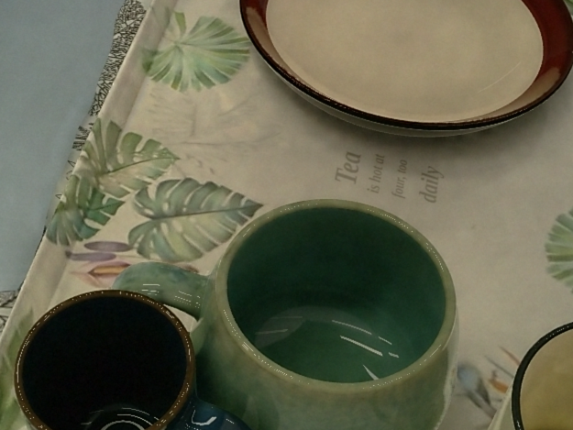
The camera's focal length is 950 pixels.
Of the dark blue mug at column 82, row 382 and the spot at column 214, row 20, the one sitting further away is the spot at column 214, row 20.
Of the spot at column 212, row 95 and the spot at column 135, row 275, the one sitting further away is the spot at column 212, row 95.
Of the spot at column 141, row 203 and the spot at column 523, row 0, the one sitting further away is the spot at column 523, row 0.
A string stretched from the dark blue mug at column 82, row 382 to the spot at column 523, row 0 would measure 15.1 inches.
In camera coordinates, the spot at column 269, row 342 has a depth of 17.3 inches.
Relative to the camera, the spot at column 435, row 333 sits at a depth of 16.2 inches.
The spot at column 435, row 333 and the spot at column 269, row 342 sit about 3.1 inches from each other.
